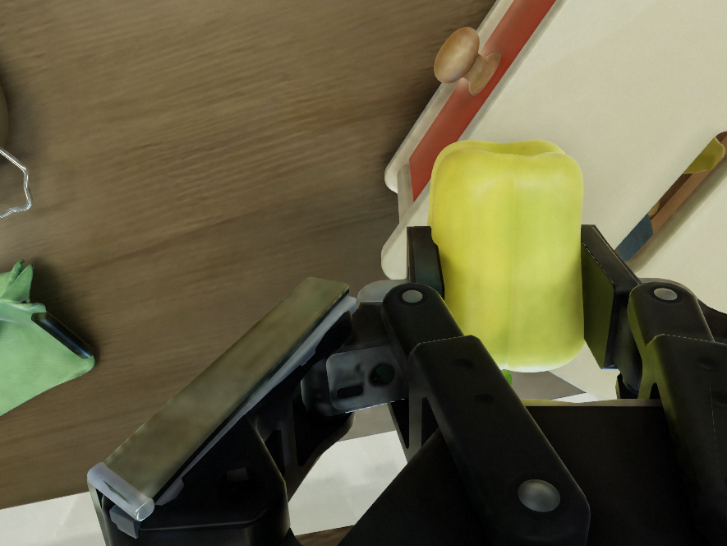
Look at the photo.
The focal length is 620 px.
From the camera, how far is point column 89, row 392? 39.1 cm.
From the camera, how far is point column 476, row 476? 7.8 cm.
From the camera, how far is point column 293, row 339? 10.6 cm.
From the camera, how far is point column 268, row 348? 10.4 cm.
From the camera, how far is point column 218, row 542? 7.9 cm.
